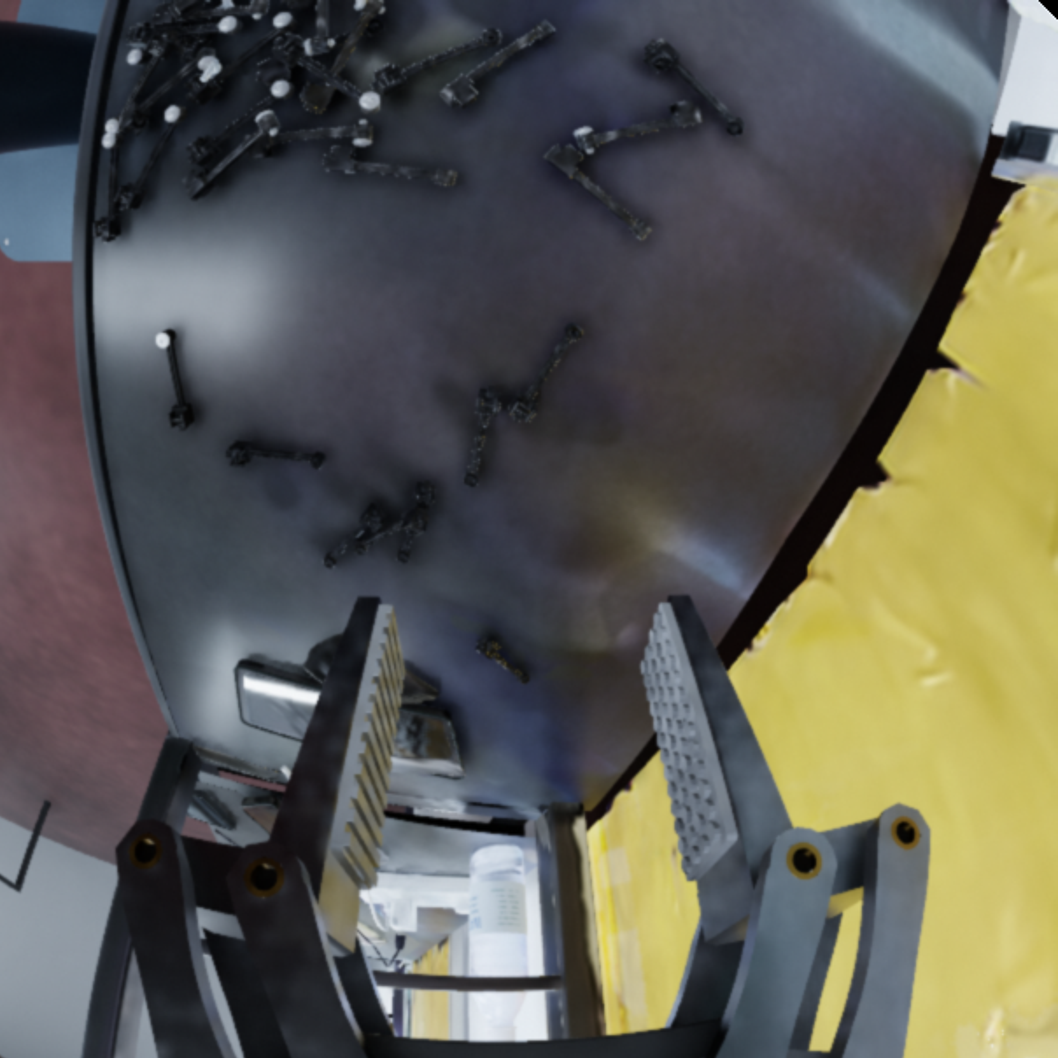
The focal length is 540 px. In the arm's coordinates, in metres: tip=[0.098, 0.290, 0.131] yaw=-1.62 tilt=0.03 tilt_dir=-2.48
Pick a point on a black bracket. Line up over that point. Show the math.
Black bracket: pixel (296, 53)
Where the gripper would land: (504, 388)
Error right in the image: about -0.074 m
Error up in the image: about 0.148 m
Image right, in the arm's axes = (cos(yaw), sin(yaw)) = (cos(-1.62), sin(-1.62)) = (-0.049, -0.999)
Image up, in the arm's axes = (-sin(yaw), cos(yaw)) = (0.999, -0.049)
Move = error right * image right + error up * image up = -0.074 * (-0.049, -0.999) + 0.148 * (0.999, -0.049) = (0.151, 0.067) m
Goal = tip + move = (0.098, 0.290) + (0.151, 0.067) = (0.249, 0.357) m
Length of the move = sqrt(0.151^2 + 0.067^2) = 0.165 m
Lined up before moving (within 0.02 m)? 0.165 >= 0.02, so no
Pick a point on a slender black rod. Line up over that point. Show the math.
Slender black rod: pixel (163, 340)
Where the gripper would land: (504, 388)
Error right in the image: about -0.150 m
Error up in the image: about 0.039 m
Image right, in the arm's axes = (cos(yaw), sin(yaw)) = (cos(-1.62), sin(-1.62)) = (-0.049, -0.999)
Image up, in the arm's axes = (-sin(yaw), cos(yaw)) = (0.999, -0.049)
Move = error right * image right + error up * image up = -0.150 * (-0.049, -0.999) + 0.039 * (0.999, -0.049) = (0.046, 0.148) m
Goal = tip + move = (0.098, 0.290) + (0.046, 0.148) = (0.144, 0.438) m
Length of the move = sqrt(0.046^2 + 0.148^2) = 0.155 m
Lined up before moving (within 0.02 m)? 0.155 >= 0.02, so no
